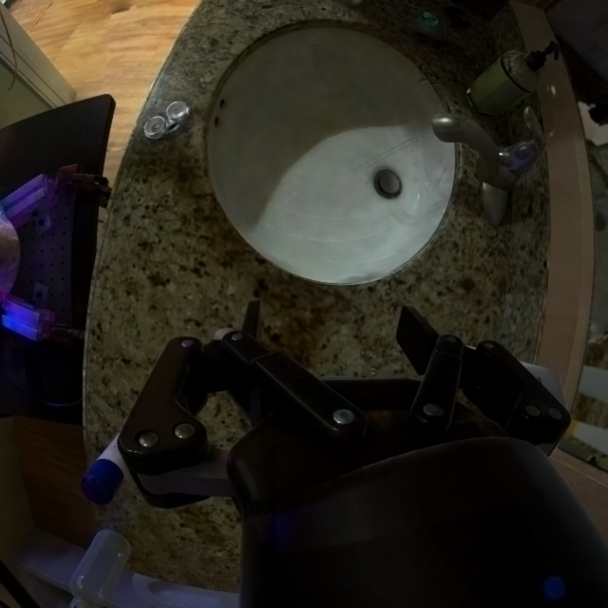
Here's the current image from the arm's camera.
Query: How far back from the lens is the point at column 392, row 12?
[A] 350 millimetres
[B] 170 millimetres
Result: A
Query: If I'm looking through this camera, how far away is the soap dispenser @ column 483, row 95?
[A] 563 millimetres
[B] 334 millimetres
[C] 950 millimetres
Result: B
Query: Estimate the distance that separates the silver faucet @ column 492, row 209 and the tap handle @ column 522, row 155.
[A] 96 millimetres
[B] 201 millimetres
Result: A
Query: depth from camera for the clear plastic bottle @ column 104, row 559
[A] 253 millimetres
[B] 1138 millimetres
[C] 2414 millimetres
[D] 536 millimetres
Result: A
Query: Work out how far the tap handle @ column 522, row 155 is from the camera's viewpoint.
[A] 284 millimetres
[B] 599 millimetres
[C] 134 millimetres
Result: A
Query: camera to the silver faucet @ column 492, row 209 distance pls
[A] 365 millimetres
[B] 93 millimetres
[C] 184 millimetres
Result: A
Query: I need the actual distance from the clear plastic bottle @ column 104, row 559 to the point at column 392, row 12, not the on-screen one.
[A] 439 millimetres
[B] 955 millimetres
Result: B
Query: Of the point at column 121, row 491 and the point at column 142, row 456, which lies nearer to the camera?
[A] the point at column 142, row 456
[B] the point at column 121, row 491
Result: A
